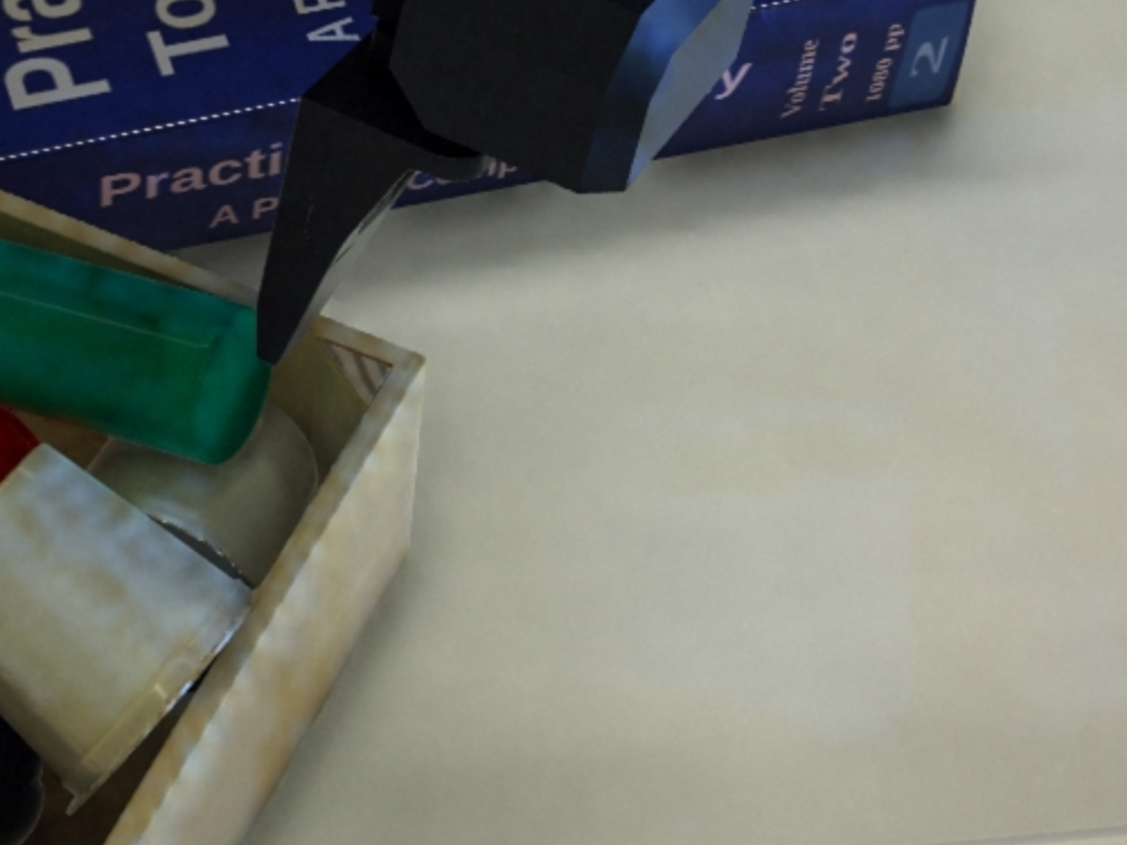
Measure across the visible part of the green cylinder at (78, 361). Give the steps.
True size ≈ 2.9 cm
Endpoints: (62, 423), (104, 266)
Apparent size = √((104 − 62)² + (423 − 266)²) = 163 px
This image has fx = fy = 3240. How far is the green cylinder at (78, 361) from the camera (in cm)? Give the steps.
Depth = focal length × true size ÷ apparent size = 3240 × 2.9 ÷ 163 = 57.6 cm
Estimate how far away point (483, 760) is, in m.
0.60
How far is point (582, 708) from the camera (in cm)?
60.8
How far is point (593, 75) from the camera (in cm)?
47.4
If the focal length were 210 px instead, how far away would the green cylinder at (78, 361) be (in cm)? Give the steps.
Depth = focal length × true size ÷ apparent size = 210 × 2.9 ÷ 163 = 3.7 cm
